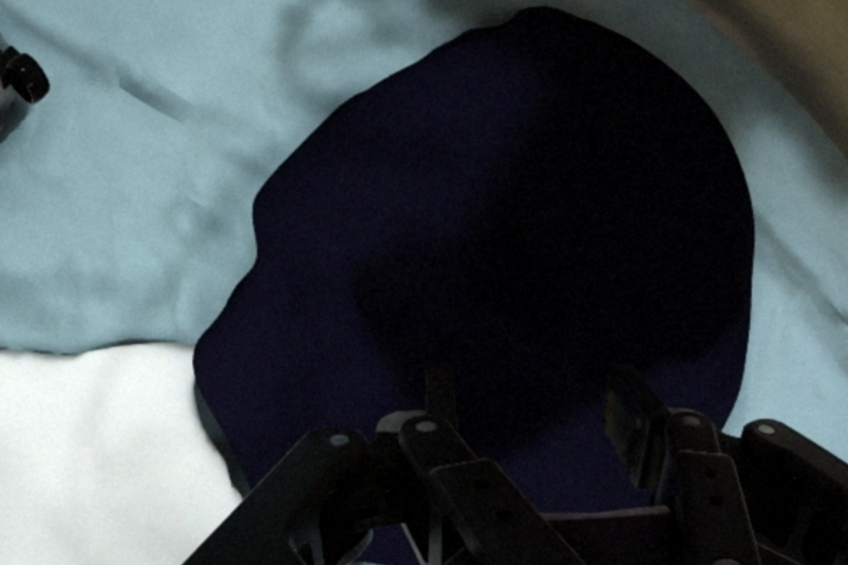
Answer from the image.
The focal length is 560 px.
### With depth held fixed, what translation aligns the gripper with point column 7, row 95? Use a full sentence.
Lining up the fingers on point column 7, row 95 means moving them 247 millimeters left and 117 millimeters up.

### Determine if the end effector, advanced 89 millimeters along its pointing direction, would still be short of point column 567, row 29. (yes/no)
no

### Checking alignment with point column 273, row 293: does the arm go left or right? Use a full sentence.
Horizontally, point column 273, row 293 is offset from the gripper to the left.

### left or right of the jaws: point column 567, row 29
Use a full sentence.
With the gripper as reference, point column 567, row 29 sits to the right.

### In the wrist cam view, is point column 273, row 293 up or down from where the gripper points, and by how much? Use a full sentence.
In the tool frame, the up-or-down offset from the tool line to point column 273, row 293 is 14 millimeters up.

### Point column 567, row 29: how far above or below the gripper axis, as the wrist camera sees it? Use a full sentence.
On the wrist cam picture, point column 567, row 29 is away from where the fingers aim, vertically, by 121 millimeters up.

